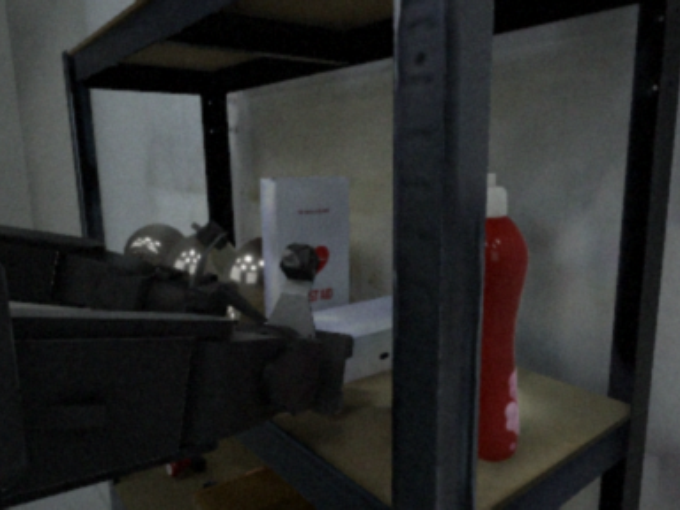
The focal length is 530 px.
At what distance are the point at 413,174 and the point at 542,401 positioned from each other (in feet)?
1.109

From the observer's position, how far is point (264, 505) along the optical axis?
0.851m

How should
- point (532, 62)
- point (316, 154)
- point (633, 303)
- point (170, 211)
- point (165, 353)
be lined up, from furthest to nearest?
1. point (170, 211)
2. point (316, 154)
3. point (532, 62)
4. point (633, 303)
5. point (165, 353)

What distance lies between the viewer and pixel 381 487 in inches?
15.71

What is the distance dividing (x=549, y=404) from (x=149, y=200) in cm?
145.9

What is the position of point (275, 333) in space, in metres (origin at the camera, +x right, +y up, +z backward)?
(-0.050, -0.061, -0.405)

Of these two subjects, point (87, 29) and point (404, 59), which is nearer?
point (404, 59)

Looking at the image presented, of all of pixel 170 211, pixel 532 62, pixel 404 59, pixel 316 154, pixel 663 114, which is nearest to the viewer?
pixel 404 59

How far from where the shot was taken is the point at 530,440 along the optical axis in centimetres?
46.0

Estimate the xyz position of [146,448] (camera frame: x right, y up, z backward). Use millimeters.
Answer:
(-96, -96, -263)

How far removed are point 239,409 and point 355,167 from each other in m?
0.617

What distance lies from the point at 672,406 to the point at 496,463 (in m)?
0.244

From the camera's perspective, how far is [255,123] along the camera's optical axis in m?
1.118

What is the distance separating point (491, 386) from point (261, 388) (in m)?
0.186

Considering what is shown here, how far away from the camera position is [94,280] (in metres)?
0.619

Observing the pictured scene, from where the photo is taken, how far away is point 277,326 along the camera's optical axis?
0.409 meters

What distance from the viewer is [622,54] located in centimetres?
53.2

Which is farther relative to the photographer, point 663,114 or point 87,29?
point 87,29

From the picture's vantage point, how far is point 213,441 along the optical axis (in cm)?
30.2

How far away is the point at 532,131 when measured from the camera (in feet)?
2.042

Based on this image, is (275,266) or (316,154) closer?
(275,266)

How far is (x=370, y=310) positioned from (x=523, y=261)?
1.000 ft

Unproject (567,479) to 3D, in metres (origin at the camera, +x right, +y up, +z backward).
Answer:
(0.198, -0.195, -0.452)
